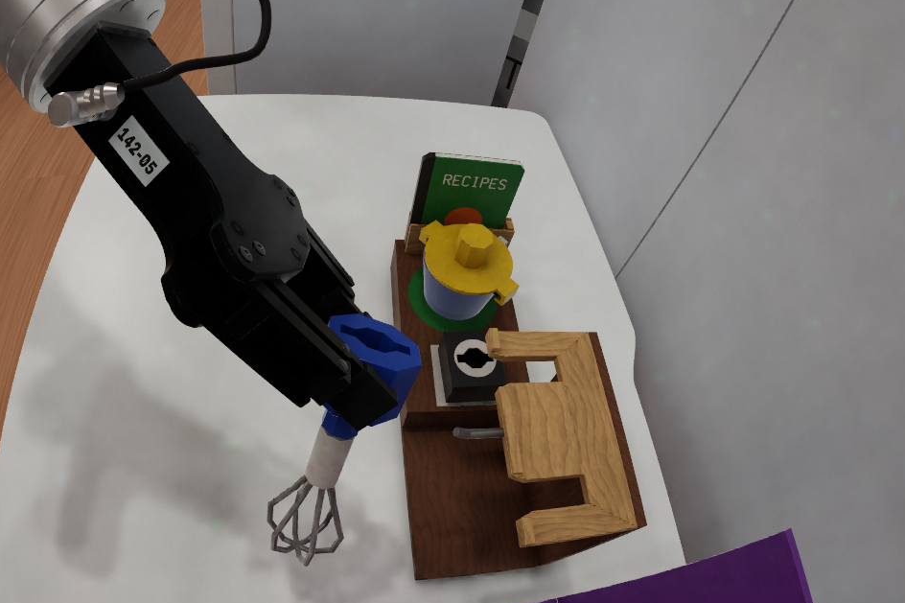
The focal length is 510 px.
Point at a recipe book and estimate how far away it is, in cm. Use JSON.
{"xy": [459, 187], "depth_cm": 39.0}
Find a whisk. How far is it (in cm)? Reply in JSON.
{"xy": [331, 458], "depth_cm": 18.8}
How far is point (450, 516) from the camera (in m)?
0.354
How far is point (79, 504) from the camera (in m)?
0.296
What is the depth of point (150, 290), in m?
0.411
